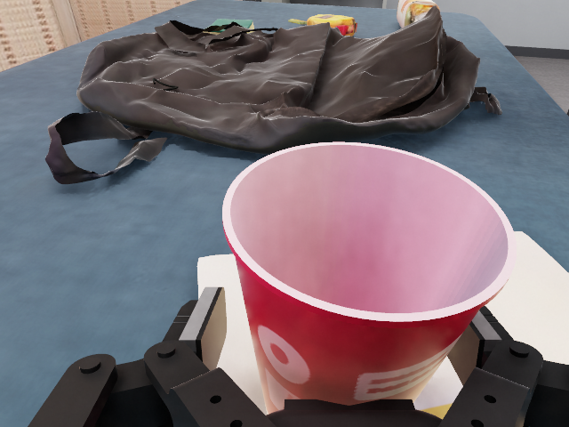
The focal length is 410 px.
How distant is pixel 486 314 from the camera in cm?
14.0

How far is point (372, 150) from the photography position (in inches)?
5.47

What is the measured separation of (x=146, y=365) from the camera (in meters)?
0.112

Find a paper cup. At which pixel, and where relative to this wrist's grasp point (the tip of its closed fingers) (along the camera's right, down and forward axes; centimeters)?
[349,260], offset (0.7, -1.7, -0.2)

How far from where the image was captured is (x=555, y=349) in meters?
0.190

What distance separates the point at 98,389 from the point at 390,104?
1.159ft

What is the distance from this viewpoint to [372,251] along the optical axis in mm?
158

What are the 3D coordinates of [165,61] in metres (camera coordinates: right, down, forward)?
(-0.145, -0.186, 0.513)

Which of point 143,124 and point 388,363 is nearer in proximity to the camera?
point 388,363

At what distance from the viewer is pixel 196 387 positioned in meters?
0.095

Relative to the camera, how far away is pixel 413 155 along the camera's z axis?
0.135m

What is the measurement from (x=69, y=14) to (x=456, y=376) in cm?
82.7

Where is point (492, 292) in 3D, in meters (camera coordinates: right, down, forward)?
(0.045, 0.017, 0.086)

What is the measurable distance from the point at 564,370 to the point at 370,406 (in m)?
0.059

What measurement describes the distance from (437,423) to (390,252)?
0.234ft

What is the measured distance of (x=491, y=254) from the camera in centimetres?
10.9

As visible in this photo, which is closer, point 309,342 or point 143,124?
point 309,342

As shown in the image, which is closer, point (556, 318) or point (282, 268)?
point (282, 268)

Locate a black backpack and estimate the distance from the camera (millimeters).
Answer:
(277, 97), 402 millimeters
